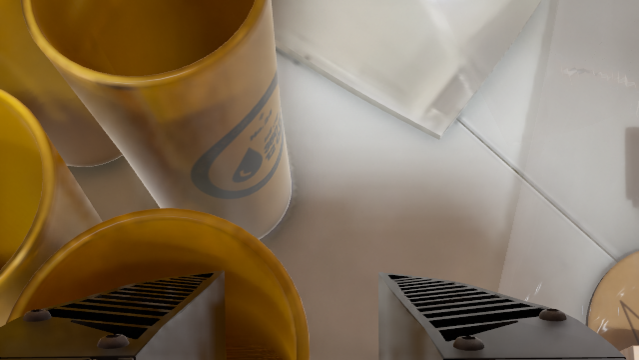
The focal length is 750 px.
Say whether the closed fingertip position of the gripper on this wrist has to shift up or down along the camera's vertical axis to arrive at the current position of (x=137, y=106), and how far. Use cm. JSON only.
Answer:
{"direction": "up", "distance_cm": 5.1}

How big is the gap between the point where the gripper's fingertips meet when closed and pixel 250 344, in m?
0.105

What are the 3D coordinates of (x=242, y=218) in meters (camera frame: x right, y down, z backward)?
(-0.029, 0.015, -0.283)

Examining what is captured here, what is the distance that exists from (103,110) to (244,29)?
46mm

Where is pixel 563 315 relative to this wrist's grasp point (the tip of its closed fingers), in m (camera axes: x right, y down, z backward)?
(0.039, -0.012, 0.043)

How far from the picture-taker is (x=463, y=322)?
112mm

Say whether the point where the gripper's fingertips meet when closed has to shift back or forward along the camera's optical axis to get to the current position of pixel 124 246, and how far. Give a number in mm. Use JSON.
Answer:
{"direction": "forward", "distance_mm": 26}

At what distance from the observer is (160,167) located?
9.28 inches

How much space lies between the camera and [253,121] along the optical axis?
0.230 meters

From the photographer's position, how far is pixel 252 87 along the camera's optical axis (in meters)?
0.214

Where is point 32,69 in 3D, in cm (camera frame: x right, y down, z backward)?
(-9.7, -3.7, -25.3)

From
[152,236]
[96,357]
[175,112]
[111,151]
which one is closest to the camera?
[96,357]

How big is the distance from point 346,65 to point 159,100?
0.162 meters

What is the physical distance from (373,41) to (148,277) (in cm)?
19.1

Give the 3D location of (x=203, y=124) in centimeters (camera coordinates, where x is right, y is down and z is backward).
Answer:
(-3.3, -1.6, -21.2)

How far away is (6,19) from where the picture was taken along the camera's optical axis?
22.7 cm

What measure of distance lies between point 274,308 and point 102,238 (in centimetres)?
4.7

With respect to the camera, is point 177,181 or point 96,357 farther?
point 177,181

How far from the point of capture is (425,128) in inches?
13.03

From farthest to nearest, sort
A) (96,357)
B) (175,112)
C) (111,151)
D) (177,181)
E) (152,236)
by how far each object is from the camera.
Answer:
(111,151), (177,181), (175,112), (152,236), (96,357)

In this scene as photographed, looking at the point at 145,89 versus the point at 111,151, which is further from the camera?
the point at 111,151

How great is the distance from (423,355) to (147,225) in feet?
0.288

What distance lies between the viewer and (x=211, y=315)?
136 millimetres

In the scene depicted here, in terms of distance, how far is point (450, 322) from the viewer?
4.37 inches

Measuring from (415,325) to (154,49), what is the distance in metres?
0.185

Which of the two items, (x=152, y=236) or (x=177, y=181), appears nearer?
(x=152, y=236)

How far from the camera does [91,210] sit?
0.211 metres
